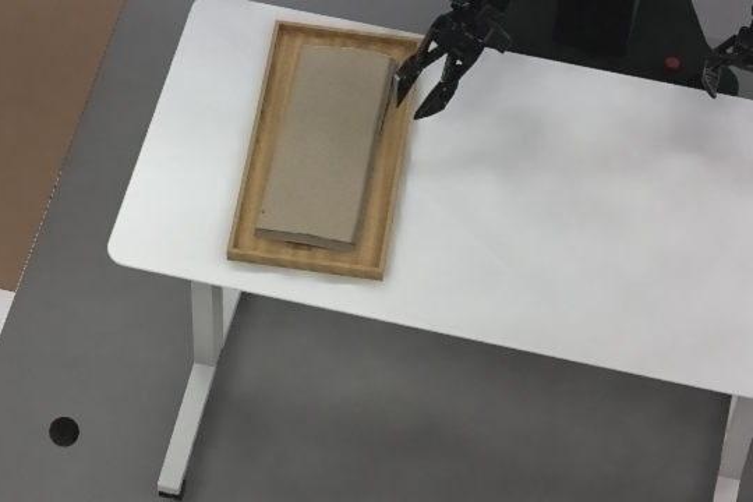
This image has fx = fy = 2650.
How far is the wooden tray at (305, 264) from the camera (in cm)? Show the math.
Actual span: about 25.2 cm
Edge pixels: (225, 253), (377, 274)
Span in the image = sqrt((377 - 225)^2 + (274 - 253)^2) = 153 px
Depth = focal length * actual span / span in the image = 2650 * 25.2 / 153 = 436.5 cm
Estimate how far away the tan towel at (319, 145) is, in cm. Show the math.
Actual span: about 17.0 cm
Edge pixels: (278, 135), (375, 159)
Span in the image = sqrt((375 - 278)^2 + (159 - 135)^2) = 100 px
Depth = focal length * actual span / span in the image = 2650 * 17.0 / 100 = 450.5 cm
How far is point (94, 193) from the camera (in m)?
5.41
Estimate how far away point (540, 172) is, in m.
4.48
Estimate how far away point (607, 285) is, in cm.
435.1
